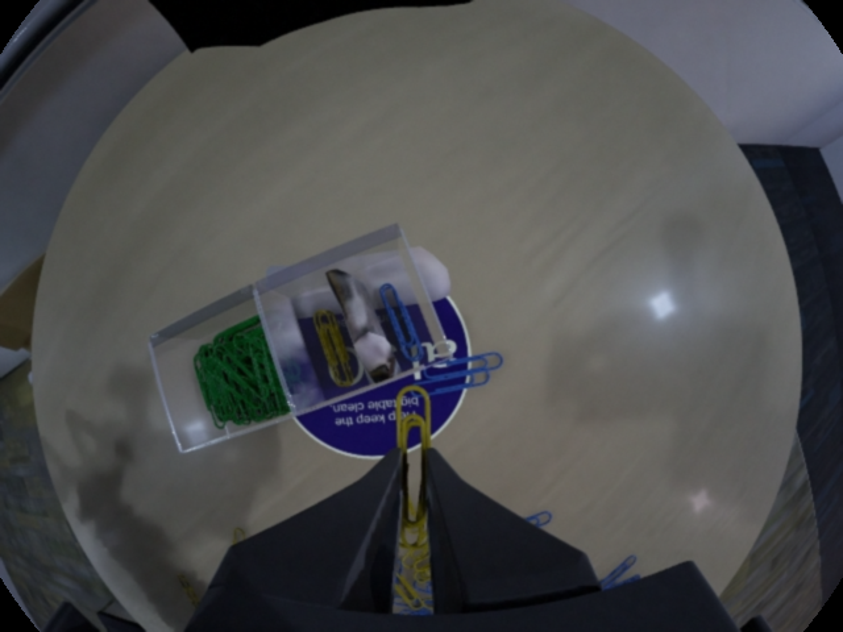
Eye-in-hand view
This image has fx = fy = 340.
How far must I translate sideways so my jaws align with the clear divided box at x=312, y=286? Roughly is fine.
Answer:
Approximately 0.07 m to the left.
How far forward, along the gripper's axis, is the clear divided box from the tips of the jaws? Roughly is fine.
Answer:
Still 0.12 m.
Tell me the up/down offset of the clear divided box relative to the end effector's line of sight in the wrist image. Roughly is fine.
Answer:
About 0.04 m up.
